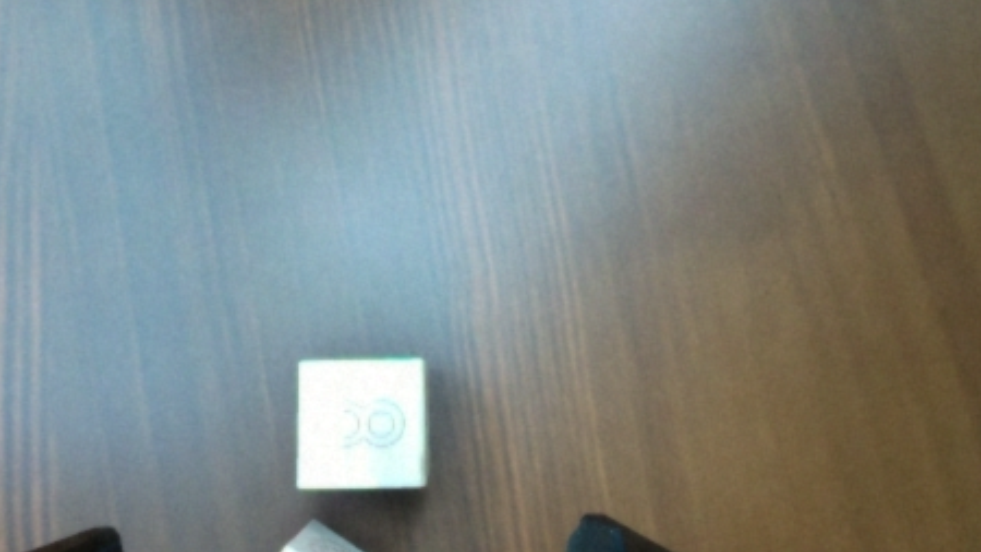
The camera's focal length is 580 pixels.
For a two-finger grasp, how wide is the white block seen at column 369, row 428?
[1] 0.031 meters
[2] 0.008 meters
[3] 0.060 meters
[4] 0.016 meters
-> 1
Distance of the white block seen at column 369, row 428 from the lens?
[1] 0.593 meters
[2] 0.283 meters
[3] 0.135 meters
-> 3
